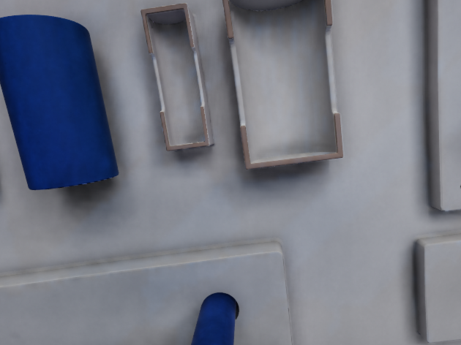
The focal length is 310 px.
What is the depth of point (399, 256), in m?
0.150
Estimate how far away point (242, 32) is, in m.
0.125
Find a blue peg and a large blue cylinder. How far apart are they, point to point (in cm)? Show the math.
Blue peg: pixel (215, 319), depth ~ 12.1 cm
Large blue cylinder: pixel (61, 107), depth ~ 10.9 cm
Difference in the image plane ~ 9.5 cm
Depth difference = 12.1 - 10.9 = 1.2 cm
Straight-line distance = sqrt(difference in the image plane**2 + depth difference**2) = sqrt(9.5**2 + 1.2**2) = 9.6 cm
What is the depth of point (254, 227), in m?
0.148
